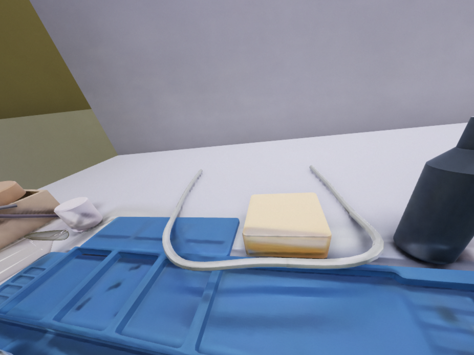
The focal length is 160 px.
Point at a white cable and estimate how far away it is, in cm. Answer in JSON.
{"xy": [257, 261], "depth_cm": 7.8}
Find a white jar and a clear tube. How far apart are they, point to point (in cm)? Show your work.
White jar: pixel (80, 220), depth: about 14.7 cm
Clear tube: pixel (1, 263), depth: about 10.5 cm
Gap across the image: about 2.4 cm
Depth gap = 14.7 - 10.5 = 4.2 cm
Straight-line distance = sqrt(gap across the image^2 + depth gap^2) = sqrt(2.4^2 + 4.2^2) = 4.8 cm
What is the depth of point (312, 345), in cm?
6.5
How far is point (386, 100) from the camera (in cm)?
27.0
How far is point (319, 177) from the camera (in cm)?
17.6
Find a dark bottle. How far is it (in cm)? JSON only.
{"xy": [442, 226], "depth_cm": 7.6}
